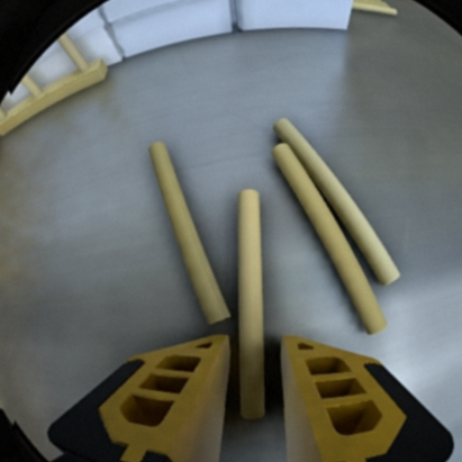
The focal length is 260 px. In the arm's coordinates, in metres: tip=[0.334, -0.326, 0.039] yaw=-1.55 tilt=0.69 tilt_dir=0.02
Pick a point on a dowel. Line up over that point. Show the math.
Dowel: pixel (327, 189)
Going straight down, the gripper lands at: (254, 344)
Offset right in the image ≈ 0.032 m
Offset up in the image ≈ 0.063 m
Image right, in the arm's axes = (cos(yaw), sin(yaw)) = (cos(-1.55), sin(-1.55)) = (0.021, -1.000)
Image up, in the arm's axes = (-sin(yaw), cos(yaw)) = (1.000, 0.021)
Move = offset right × image right + offset up × image up = 0.032 × (0.021, -1.000) + 0.063 × (1.000, 0.021) = (0.064, -0.031) m
New position = tip + move = (0.334, -0.326) + (0.064, -0.031) = (0.398, -0.357) m
Length of the move = √(0.064² + (-0.031)²) = 0.071 m
Lined up to begin with (within 0.02 m)? 0.071 ≥ 0.02, so no
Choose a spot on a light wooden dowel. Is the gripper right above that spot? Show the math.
Light wooden dowel: pixel (245, 214)
Going straight down, the gripper lands at: (254, 344)
Offset right in the image ≈ -0.003 m
Offset up in the image ≈ 0.051 m
Image right, in the arm's axes = (cos(yaw), sin(yaw)) = (cos(-1.55), sin(-1.55)) = (0.021, -1.000)
Image up, in the arm's axes = (-sin(yaw), cos(yaw)) = (1.000, 0.021)
Move = offset right × image right + offset up × image up = -0.003 × (0.021, -1.000) + 0.051 × (1.000, 0.021) = (0.051, 0.004) m
New position = tip + move = (0.334, -0.326) + (0.051, 0.004) = (0.385, -0.322) m
Length of the move = √(0.051² + 0.004²) = 0.051 m
Lined up (within 0.02 m)? 0.051 ≥ 0.02, so no
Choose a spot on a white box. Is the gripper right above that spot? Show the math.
White box: pixel (201, 17)
Going straight down, the gripper lands at: (254, 344)
Offset right in the image ≈ -0.036 m
Offset up in the image ≈ 0.220 m
Image right, in the arm's axes = (cos(yaw), sin(yaw)) = (cos(-1.55), sin(-1.55)) = (0.021, -1.000)
Image up, in the arm's axes = (-sin(yaw), cos(yaw)) = (1.000, 0.021)
Move = offset right × image right + offset up × image up = -0.036 × (0.021, -1.000) + 0.220 × (1.000, 0.021) = (0.219, 0.041) m
New position = tip + move = (0.334, -0.326) + (0.219, 0.041) = (0.553, -0.285) m
Length of the move = √(0.219² + 0.041²) = 0.223 m
Lined up (within 0.02 m)? 0.223 ≥ 0.02, so no
